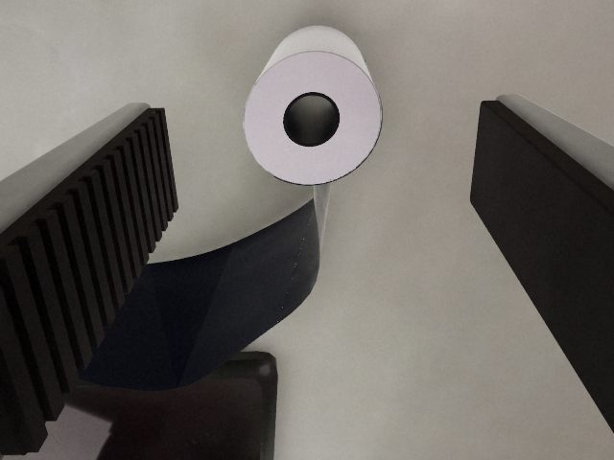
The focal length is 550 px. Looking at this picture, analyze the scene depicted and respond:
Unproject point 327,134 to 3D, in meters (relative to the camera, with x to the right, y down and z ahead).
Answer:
(0.005, -0.022, 0.127)

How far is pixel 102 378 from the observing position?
0.158 metres

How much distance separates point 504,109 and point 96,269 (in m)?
0.069

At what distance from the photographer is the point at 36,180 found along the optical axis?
6.5cm

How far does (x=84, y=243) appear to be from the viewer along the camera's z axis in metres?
0.068

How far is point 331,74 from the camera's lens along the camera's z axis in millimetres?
119

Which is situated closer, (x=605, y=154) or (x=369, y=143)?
(x=605, y=154)

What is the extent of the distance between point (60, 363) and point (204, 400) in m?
0.168

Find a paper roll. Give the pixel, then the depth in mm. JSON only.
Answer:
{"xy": [243, 287], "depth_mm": 177}

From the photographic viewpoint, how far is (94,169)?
7.2 centimetres

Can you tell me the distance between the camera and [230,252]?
19.6cm

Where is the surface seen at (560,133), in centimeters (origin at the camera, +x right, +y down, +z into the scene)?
(3.5, -1.3, 7.7)

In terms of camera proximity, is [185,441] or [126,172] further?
[185,441]

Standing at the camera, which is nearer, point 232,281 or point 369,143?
point 369,143

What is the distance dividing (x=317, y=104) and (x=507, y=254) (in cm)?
9.4

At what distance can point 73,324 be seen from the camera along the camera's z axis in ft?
0.208

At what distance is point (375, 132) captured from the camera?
0.125m

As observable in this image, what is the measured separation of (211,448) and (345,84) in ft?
0.570
